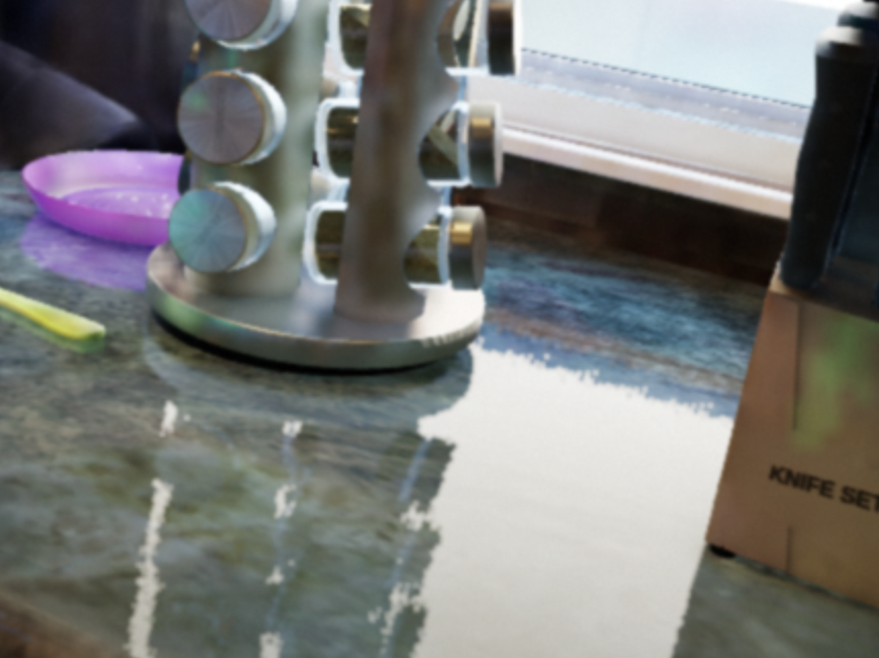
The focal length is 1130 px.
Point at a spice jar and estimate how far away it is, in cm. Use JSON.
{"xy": [473, 139], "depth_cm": 56.2}
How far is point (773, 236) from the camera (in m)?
0.861
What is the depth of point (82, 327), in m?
0.588
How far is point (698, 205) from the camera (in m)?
0.878
